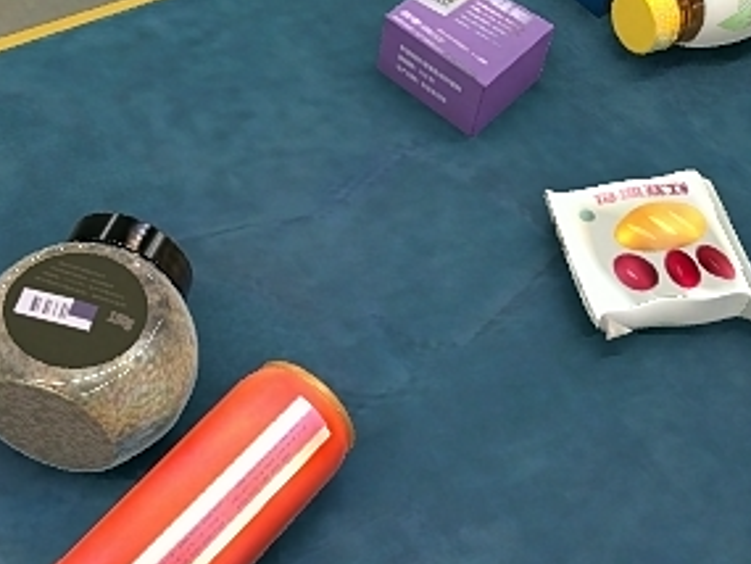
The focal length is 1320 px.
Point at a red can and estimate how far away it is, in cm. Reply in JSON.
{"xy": [188, 541], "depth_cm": 50.4}
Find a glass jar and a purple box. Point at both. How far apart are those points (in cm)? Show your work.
Glass jar: pixel (109, 328), depth ~ 54.1 cm
Purple box: pixel (451, 59), depth ~ 69.5 cm
Difference in the image plane ~ 21.1 cm
Depth difference = 69.5 - 54.1 = 15.4 cm
Straight-line distance = sqrt(difference in the image plane**2 + depth difference**2) = sqrt(21.1**2 + 15.4**2) = 26.1 cm
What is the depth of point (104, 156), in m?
0.69
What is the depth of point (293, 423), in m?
0.54
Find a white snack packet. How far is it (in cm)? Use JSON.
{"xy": [657, 264], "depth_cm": 63.6}
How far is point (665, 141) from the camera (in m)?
0.73
